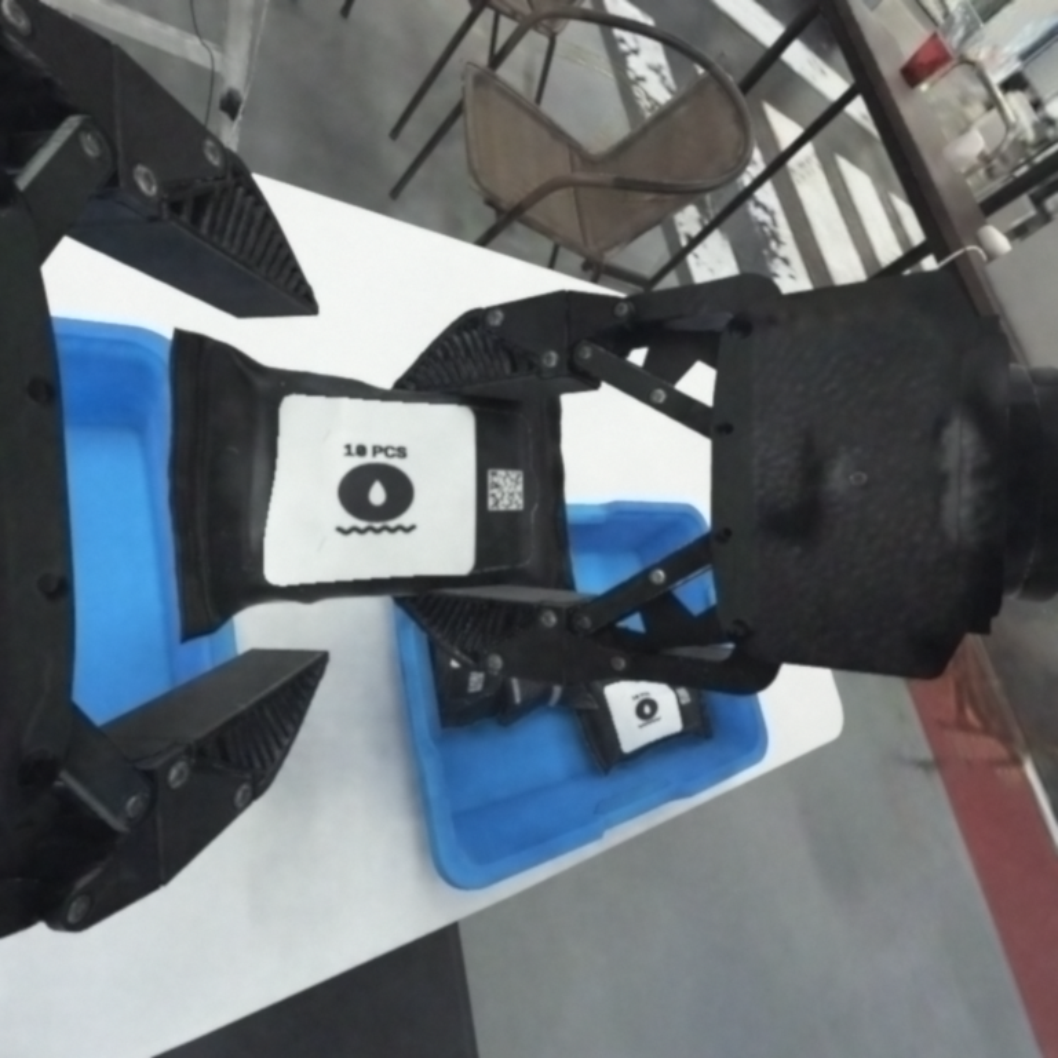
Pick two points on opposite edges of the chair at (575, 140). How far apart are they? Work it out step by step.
True size ~ 59.1 cm
Edges: (461, 80), (692, 203)
Apparent size = sqrt((692 - 461)**2 + (203 - 80)**2) = 262 px
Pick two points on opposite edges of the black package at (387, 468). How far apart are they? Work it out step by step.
True size ~ 12.8 cm
Edges: (168, 486), (563, 455)
Apparent size = sqrt((563 - 168)**2 + (486 - 455)**2) = 396 px
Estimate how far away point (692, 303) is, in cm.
14.3
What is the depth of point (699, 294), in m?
0.142
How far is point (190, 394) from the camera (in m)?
0.162
